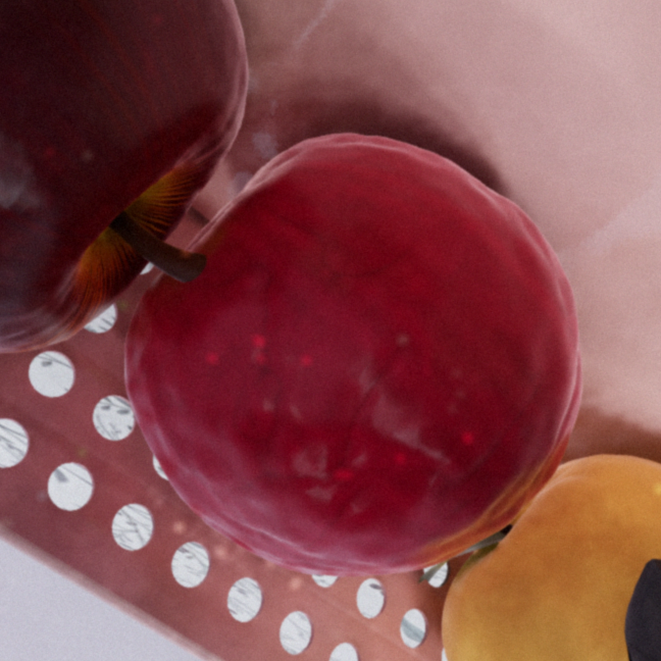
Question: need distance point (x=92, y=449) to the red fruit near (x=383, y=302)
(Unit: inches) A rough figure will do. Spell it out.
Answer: Three inches.

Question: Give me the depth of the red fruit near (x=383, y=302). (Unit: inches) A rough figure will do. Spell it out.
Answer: Four inches.

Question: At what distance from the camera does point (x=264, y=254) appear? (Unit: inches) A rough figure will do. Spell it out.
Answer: Four inches.

